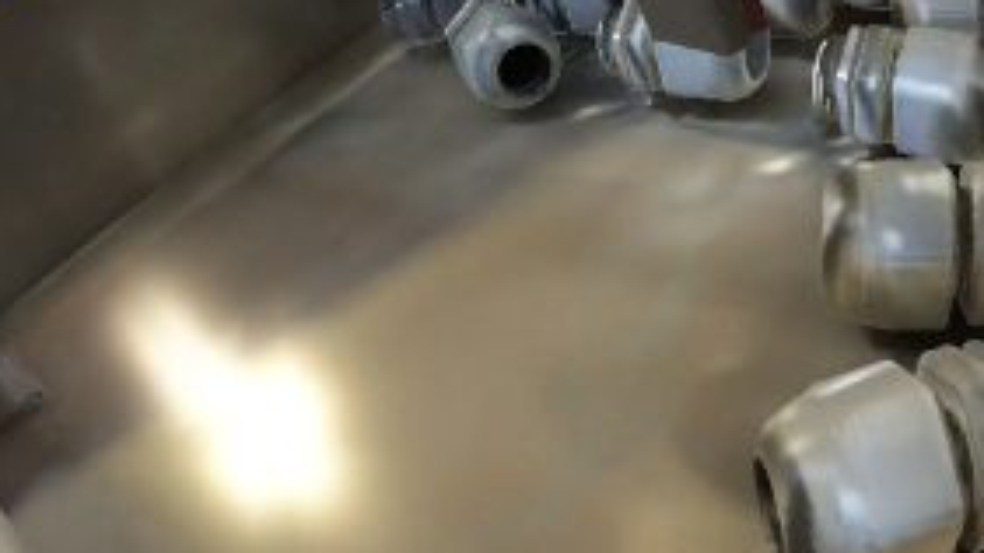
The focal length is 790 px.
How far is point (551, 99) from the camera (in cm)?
24.4
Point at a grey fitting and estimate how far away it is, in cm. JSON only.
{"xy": [523, 68], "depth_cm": 24.3}
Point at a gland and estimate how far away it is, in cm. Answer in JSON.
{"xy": [898, 239], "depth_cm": 10.9}
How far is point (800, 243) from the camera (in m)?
0.154
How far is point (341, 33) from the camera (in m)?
0.350
